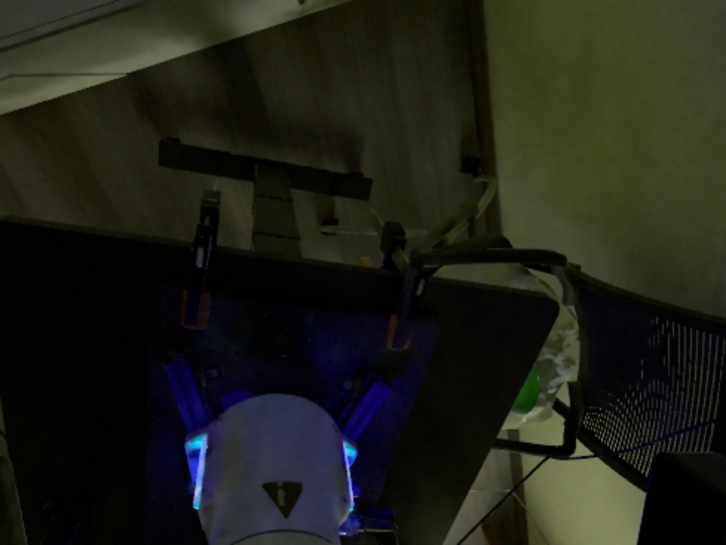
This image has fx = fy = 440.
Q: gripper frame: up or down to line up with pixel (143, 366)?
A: down
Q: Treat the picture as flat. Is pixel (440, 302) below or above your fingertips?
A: above
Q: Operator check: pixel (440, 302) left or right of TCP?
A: right
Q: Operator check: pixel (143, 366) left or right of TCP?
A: left
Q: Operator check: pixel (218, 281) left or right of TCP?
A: left
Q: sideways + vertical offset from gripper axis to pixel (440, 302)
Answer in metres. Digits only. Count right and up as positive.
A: (0.129, -0.069)
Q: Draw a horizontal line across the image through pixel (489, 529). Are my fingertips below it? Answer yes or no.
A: no
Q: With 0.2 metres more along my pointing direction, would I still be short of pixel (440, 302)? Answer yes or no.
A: yes
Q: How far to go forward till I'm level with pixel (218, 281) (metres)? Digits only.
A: 0.367
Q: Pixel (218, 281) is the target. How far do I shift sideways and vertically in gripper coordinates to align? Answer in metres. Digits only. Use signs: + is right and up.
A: (-0.104, -0.038)
